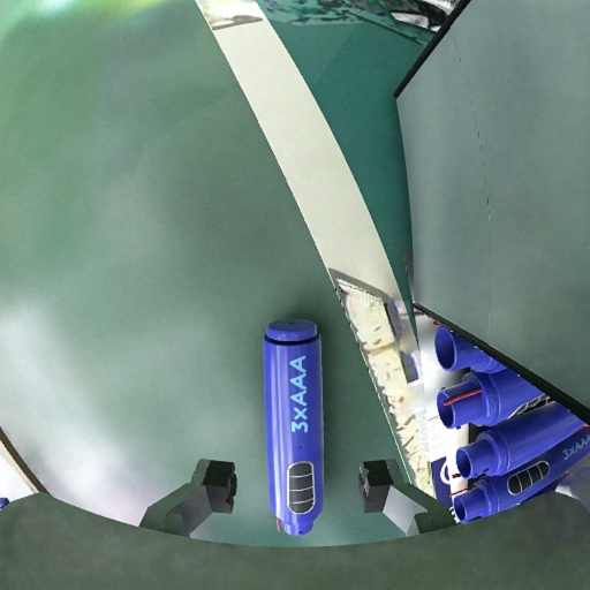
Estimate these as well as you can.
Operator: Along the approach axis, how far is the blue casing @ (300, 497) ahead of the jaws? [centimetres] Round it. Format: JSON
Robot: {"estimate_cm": 4}
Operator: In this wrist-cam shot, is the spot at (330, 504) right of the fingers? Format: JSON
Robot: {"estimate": true}
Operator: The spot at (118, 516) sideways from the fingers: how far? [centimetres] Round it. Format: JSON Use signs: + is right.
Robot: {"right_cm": -20}
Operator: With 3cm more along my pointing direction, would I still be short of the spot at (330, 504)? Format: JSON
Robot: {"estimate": true}
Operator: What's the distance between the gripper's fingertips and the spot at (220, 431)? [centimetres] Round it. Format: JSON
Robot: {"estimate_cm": 10}
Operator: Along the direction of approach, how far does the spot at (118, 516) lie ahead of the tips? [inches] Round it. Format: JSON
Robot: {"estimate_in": 3}
